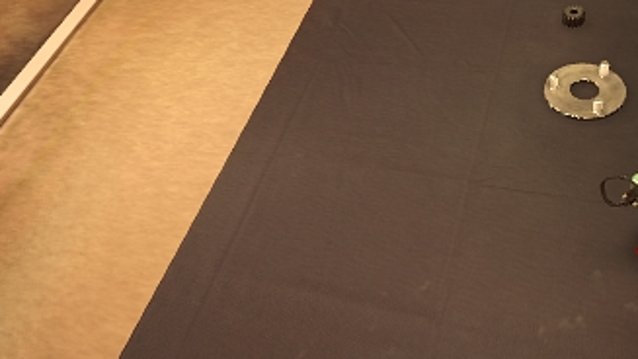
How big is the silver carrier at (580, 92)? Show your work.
Actual span ≈ 14.0 cm
Edge pixels: (544, 96), (626, 87)
Apparent span = √((626 − 544)² + (96 − 87)²) = 82 px
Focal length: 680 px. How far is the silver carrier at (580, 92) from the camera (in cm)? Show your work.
Depth = focal length × actual span ÷ apparent span = 680 × 14.0 ÷ 82 = 116.1 cm
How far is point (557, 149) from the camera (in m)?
1.145
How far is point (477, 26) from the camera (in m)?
1.409
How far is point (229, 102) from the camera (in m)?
2.736
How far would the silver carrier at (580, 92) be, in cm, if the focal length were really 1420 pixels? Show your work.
Depth = focal length × actual span ÷ apparent span = 1420 × 14.0 ÷ 82 = 242.4 cm
